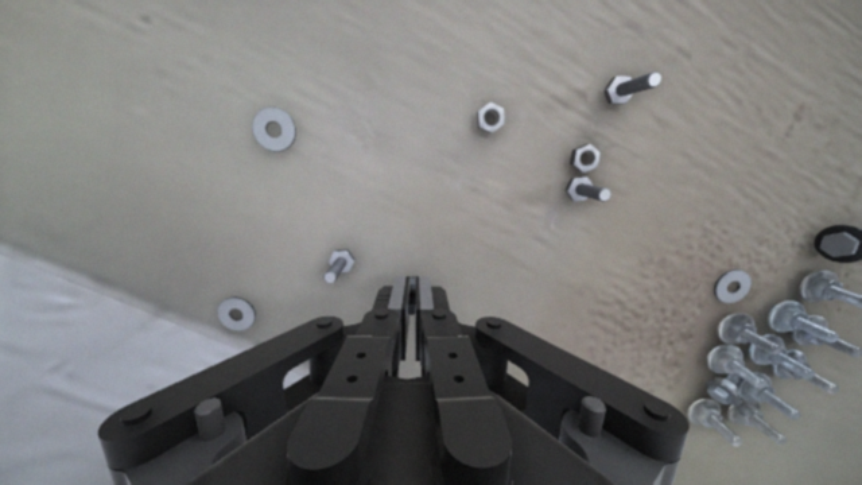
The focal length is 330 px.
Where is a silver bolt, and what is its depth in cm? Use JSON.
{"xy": [345, 259], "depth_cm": 17.0}
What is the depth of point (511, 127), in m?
0.16
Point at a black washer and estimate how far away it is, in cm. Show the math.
Location: (841, 259)
Edge pixels: (837, 225), (837, 262)
Apparent size = 262 - 225 = 37 px
Actual size: about 2.0 cm
Depth = focal length * actual size / apparent size = 330 * 2.0 / 37 = 17.8 cm
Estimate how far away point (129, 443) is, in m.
0.06
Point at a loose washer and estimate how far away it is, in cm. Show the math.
Location: (249, 315)
Edge pixels: (223, 300), (249, 327)
Apparent size = sqrt((249 - 223)^2 + (327 - 300)^2) = 37 px
Actual size: about 2.0 cm
Depth = focal length * actual size / apparent size = 330 * 2.0 / 37 = 17.8 cm
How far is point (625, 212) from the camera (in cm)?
17.3
